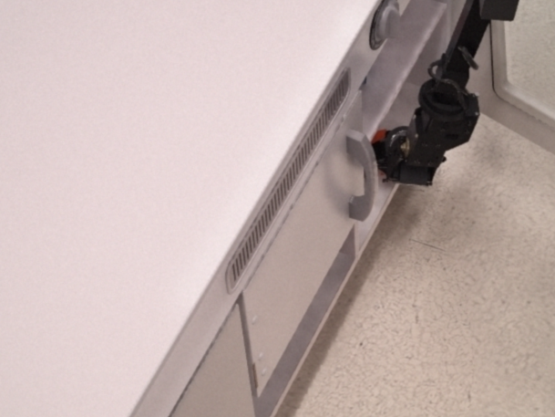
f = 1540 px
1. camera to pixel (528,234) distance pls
About 1.76 m from the camera.
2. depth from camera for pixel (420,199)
About 1.80 m.
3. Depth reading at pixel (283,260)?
I'd say 1.34 m.
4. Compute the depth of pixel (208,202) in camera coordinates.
It's roughly 1.20 m from the lens.
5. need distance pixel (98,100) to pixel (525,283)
Best guess: 0.64 m.
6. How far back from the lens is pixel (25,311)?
1.15 m from the camera.
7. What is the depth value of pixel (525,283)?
1.73 m, roughly.
